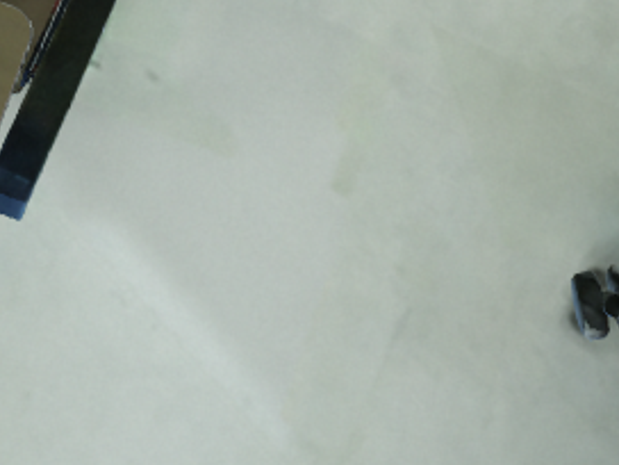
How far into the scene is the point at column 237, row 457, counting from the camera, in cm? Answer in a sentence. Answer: That's 293 centimeters.
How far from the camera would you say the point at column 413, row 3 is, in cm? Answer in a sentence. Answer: It's roughly 294 centimeters from the lens.
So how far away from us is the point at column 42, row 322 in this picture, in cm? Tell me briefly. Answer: Roughly 292 centimeters.
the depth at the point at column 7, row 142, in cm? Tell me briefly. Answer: Looks like 215 centimeters.
